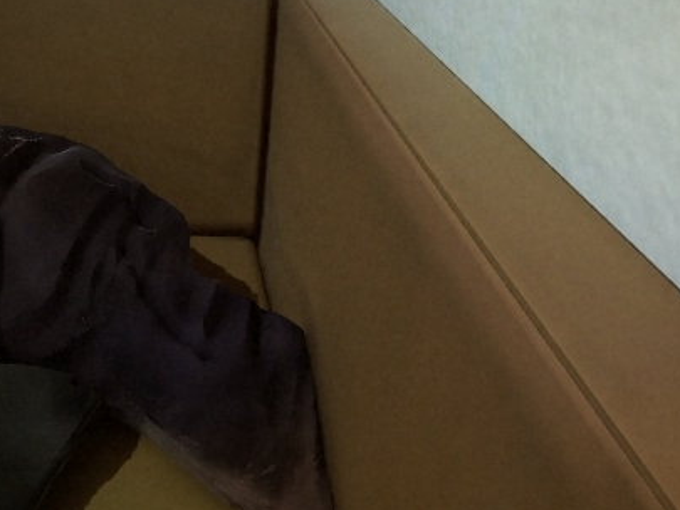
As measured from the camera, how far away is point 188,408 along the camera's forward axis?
0.41 meters

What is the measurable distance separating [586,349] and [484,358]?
1.81 inches

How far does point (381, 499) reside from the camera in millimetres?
338

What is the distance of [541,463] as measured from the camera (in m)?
0.20

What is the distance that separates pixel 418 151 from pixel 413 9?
0.24m

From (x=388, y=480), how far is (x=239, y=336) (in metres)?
0.16

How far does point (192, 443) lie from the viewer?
0.41 meters

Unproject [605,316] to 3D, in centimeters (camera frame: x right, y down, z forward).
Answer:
(8.9, 2.0, 21.1)

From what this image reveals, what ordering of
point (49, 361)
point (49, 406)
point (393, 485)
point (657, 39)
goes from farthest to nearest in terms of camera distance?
point (49, 361) > point (49, 406) > point (393, 485) > point (657, 39)

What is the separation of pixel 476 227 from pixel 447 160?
54 millimetres

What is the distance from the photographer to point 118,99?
57.1 cm

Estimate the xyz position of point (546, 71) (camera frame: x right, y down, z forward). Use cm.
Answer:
(10.8, -9.6, 32.1)

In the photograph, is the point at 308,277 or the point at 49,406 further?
the point at 308,277

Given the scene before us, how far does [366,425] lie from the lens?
36.0 cm

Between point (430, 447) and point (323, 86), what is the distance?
0.27 meters

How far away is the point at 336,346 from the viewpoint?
0.41 m

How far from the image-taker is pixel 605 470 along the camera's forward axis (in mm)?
175

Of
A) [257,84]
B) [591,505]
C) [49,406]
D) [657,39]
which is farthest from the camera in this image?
[257,84]

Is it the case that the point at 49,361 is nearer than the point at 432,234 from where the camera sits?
No

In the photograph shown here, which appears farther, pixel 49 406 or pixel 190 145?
pixel 190 145

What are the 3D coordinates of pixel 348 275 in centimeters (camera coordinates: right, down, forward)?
(0.5, 1.3, 39.0)

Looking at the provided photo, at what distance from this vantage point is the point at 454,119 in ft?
1.09

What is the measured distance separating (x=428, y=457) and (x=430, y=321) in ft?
0.20
